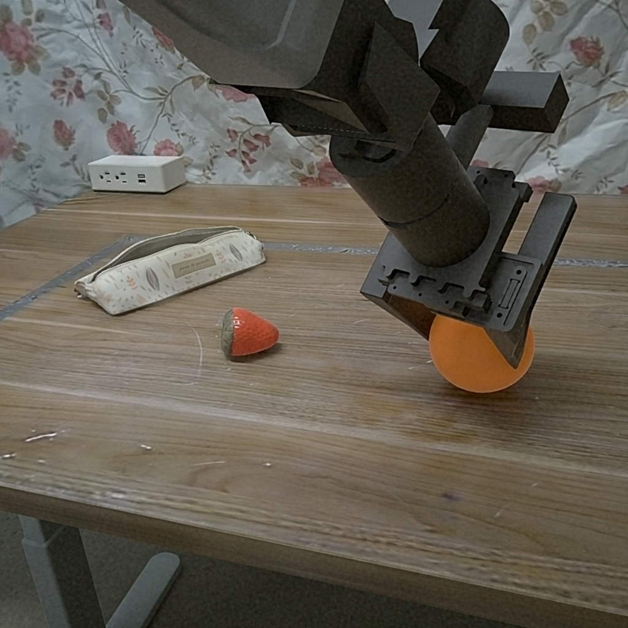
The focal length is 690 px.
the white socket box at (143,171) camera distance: 1.092 m
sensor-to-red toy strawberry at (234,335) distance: 0.574 m
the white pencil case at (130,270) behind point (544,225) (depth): 0.268 m
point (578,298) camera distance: 0.659 m
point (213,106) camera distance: 1.060 m
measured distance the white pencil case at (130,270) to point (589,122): 0.648 m
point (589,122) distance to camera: 0.938 m
